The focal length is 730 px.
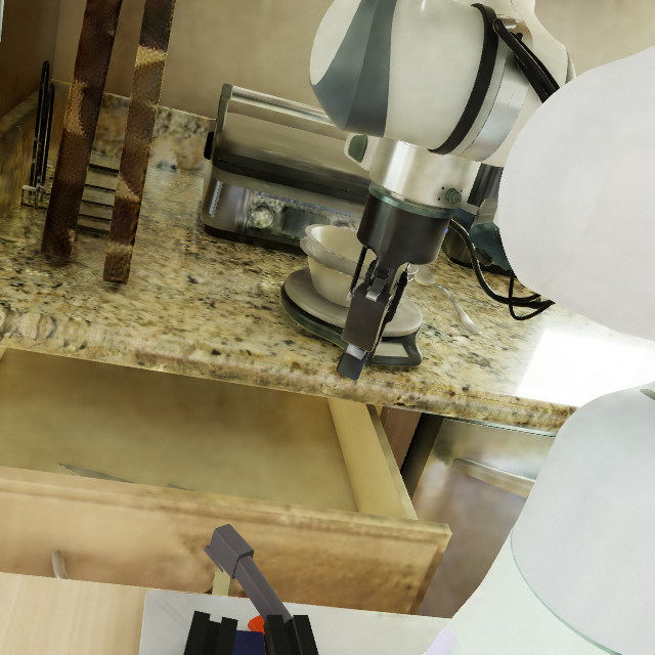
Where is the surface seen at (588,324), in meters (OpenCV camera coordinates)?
(0.395, -0.004, 1.103)

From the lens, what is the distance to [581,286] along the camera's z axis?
0.931 feet

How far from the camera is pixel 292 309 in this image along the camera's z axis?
814mm

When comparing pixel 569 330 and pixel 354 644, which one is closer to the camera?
pixel 354 644

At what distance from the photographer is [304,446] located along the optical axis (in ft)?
2.917

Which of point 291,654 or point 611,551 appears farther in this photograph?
point 291,654

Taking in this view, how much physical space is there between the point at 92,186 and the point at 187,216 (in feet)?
0.470

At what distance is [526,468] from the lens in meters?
0.865

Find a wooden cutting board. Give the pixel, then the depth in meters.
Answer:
(122,218), 0.742 meters

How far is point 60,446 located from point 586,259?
24.97 inches

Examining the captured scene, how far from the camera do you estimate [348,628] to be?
21.47 inches

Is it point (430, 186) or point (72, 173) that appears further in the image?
point (72, 173)

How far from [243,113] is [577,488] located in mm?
1033

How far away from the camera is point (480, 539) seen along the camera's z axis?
2.974 feet

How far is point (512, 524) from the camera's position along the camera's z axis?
0.902 meters

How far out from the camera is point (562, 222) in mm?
272

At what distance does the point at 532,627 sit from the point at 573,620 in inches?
0.89

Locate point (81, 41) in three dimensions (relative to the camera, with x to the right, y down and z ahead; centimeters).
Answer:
(-23.6, -27.5, 70.1)
